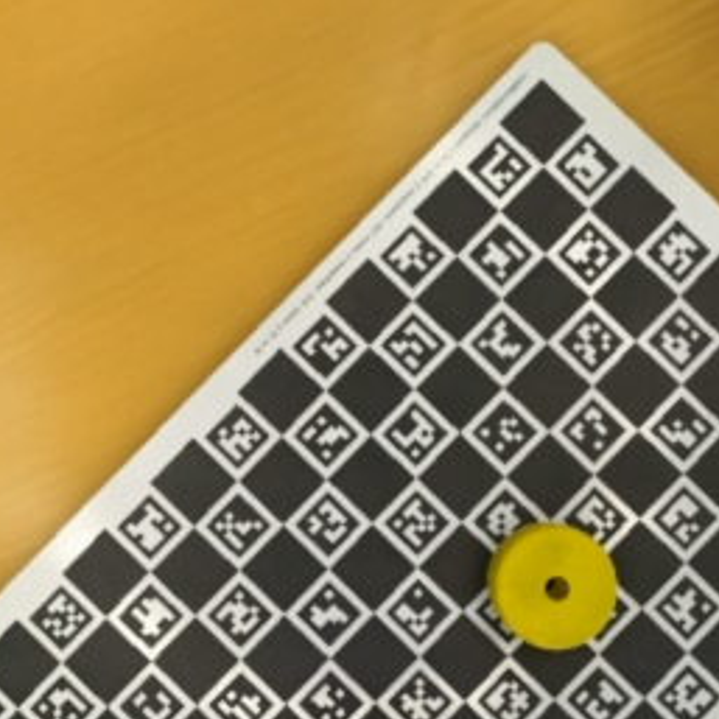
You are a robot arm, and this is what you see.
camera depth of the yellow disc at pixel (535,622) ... 0.117 m
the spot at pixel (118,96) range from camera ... 0.173 m
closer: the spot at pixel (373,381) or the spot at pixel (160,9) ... The spot at pixel (373,381)
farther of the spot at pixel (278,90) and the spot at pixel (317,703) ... The spot at pixel (278,90)
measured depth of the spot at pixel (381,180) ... 0.178 m
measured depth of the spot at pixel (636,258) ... 0.167 m
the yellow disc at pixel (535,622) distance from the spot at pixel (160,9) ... 0.229 m
